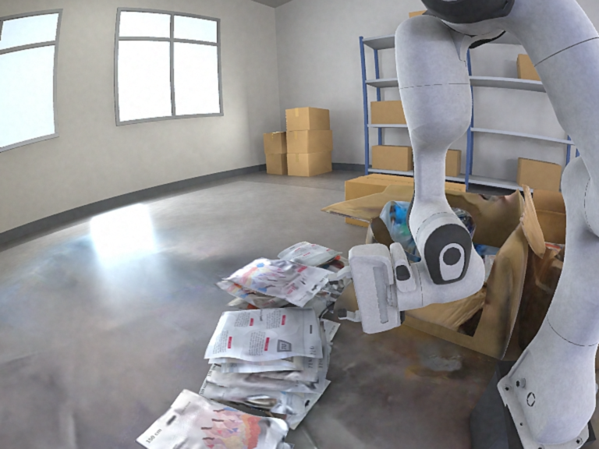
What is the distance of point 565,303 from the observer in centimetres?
23.2

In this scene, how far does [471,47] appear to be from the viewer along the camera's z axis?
11.92 inches

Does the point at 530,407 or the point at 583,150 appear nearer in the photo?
the point at 583,150

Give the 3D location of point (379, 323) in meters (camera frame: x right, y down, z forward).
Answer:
(0.162, 0.202, 0.511)

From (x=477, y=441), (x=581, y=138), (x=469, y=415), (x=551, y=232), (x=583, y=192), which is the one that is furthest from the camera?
(x=551, y=232)

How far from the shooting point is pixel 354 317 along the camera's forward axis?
1.738ft

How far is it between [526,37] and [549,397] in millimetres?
463

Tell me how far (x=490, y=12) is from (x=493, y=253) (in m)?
1.102

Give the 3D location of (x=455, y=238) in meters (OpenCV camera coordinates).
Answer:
(0.245, 0.021, 0.378)

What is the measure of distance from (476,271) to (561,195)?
100.1 cm

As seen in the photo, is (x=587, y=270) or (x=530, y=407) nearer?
(x=587, y=270)

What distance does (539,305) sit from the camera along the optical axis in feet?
1.665

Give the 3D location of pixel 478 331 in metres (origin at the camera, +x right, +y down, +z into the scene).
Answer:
(0.503, 0.301, 0.608)

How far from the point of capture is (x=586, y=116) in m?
0.155

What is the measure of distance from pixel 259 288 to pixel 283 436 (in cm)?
36.9

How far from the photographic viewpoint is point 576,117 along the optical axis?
169 millimetres

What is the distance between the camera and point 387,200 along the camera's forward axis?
960 millimetres

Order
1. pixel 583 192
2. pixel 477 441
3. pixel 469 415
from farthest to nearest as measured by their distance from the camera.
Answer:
pixel 469 415 → pixel 477 441 → pixel 583 192

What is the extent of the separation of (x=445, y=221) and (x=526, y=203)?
48.1 cm

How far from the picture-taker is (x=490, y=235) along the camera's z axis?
1083 millimetres

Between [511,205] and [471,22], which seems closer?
[471,22]

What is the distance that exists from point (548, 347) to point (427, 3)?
478 millimetres

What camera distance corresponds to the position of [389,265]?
0.442 meters
